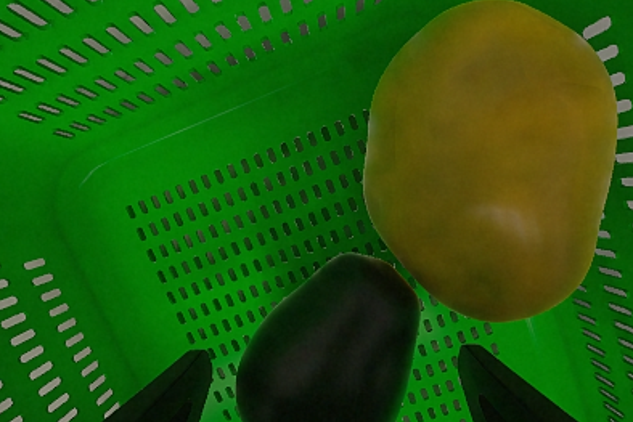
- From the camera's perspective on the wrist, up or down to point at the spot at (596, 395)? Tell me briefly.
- In the picture, down.
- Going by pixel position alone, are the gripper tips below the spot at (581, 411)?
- No.
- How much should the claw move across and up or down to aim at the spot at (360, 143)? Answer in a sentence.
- Adjust 0.013 meters to the right and 0.070 meters up.
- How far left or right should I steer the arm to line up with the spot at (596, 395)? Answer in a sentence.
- My estimate is 0.115 meters to the right.
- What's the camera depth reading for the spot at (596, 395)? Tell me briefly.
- Roughly 0.107 meters from the viewpoint.
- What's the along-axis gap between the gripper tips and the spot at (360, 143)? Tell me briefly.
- The spot at (360, 143): 0.059 meters.
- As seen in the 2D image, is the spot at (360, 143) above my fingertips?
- Yes.
